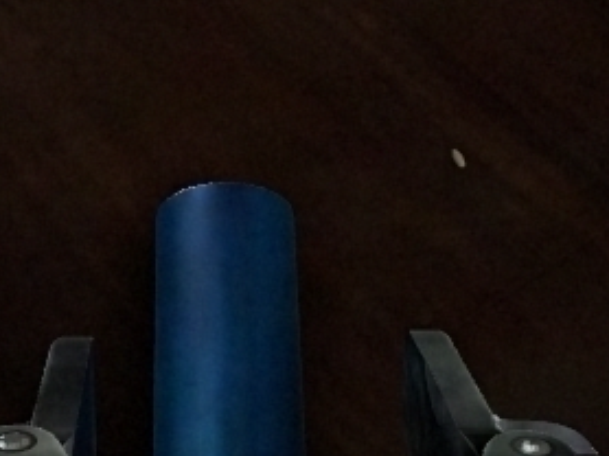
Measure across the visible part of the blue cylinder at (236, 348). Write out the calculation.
True span ≈ 2.8 cm
Edges: (155, 348), (299, 348)
Apparent span = 299 − 155 = 144 px
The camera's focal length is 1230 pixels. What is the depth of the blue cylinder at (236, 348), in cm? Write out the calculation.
Depth = focal length × true span ÷ apparent span = 1230 × 2.8 ÷ 144 = 23.9 cm
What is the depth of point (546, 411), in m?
0.255
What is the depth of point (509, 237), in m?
0.275
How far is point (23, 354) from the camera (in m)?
0.261
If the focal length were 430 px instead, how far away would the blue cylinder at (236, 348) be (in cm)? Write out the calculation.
Depth = focal length × true span ÷ apparent span = 430 × 2.8 ÷ 144 = 8.4 cm
